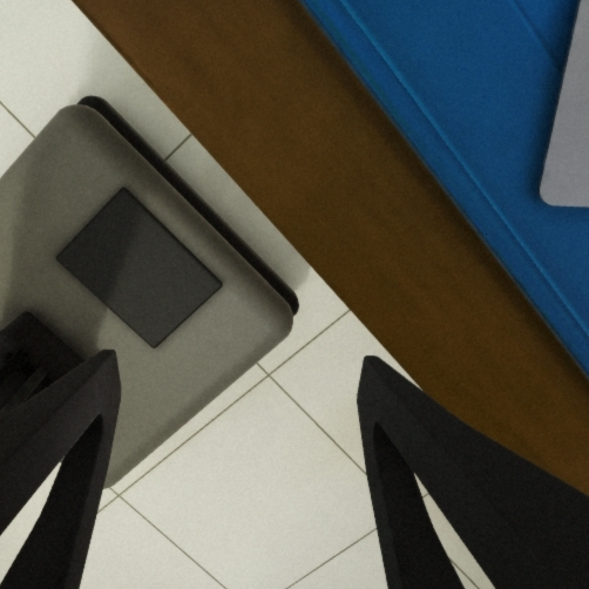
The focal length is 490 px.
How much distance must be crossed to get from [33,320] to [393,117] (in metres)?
0.687

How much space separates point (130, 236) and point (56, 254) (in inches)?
4.54

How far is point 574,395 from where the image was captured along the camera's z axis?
0.174 meters

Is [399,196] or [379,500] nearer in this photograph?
[379,500]

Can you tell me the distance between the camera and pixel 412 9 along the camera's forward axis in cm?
12.8

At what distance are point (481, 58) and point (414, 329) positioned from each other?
7.9 cm

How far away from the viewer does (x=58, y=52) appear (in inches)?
29.48

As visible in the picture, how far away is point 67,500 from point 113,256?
0.622 meters

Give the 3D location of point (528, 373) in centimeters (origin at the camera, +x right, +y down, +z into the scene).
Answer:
(7.4, 2.5, 16.9)

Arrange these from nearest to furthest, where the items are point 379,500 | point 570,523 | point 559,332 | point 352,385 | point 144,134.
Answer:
point 570,523 < point 379,500 < point 559,332 < point 144,134 < point 352,385

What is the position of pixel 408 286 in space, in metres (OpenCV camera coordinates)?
(0.034, -0.003, 0.156)

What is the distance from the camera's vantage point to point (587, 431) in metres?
0.179

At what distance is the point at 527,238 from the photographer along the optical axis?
0.152 m

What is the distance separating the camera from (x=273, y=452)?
1040 millimetres

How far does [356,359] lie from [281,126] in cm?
87.5

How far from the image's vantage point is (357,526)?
1119mm

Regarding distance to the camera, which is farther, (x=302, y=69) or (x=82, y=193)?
(x=82, y=193)

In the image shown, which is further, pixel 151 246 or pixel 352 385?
pixel 352 385

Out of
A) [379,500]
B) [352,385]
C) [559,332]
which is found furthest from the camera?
[352,385]

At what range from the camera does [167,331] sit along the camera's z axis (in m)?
0.711

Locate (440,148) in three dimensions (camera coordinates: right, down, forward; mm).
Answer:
(39, -40, 138)

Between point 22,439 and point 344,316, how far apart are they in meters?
0.896

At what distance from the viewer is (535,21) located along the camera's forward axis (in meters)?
0.133
